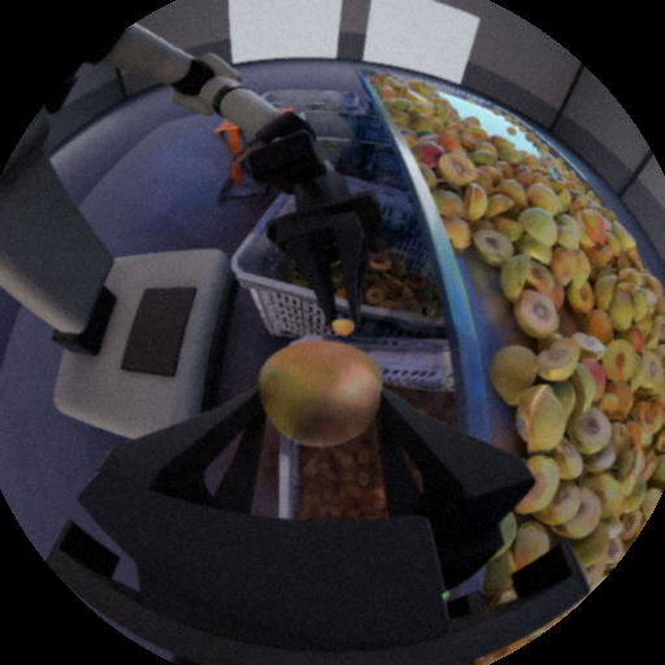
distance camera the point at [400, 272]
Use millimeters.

approx. 699 millimeters

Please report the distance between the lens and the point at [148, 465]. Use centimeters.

approx. 3.7 centimeters

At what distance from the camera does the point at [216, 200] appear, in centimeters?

approx. 86.2 centimeters

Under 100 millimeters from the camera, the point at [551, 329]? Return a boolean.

false

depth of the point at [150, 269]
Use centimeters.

approx. 50.8 centimeters

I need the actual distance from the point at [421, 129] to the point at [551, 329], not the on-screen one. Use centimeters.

approx. 52.8 centimeters

